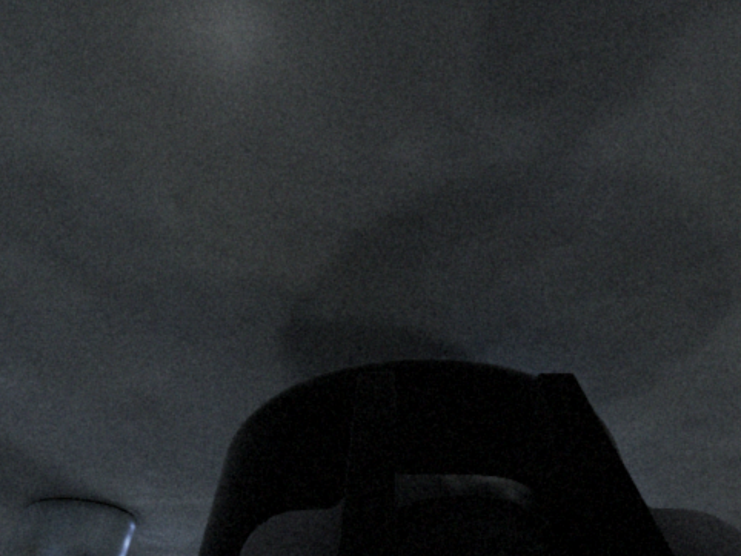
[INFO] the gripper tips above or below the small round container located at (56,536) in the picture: Above
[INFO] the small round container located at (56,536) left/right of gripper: Left
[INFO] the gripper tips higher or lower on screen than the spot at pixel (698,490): Higher
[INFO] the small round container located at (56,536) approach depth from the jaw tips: 167 mm
